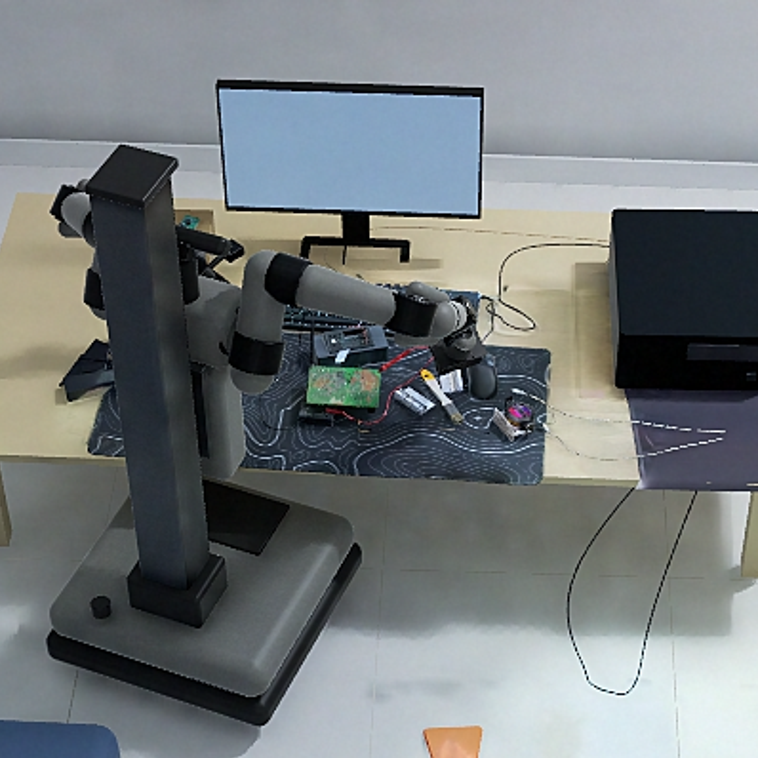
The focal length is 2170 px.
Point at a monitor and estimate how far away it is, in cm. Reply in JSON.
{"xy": [418, 130], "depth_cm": 449.7}
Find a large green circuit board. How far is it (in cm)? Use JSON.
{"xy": [330, 381], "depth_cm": 441.1}
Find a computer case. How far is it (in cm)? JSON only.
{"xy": [688, 315], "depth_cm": 439.9}
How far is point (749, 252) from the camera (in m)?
4.540
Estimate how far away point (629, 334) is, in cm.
435.9
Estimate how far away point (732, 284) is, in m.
4.466
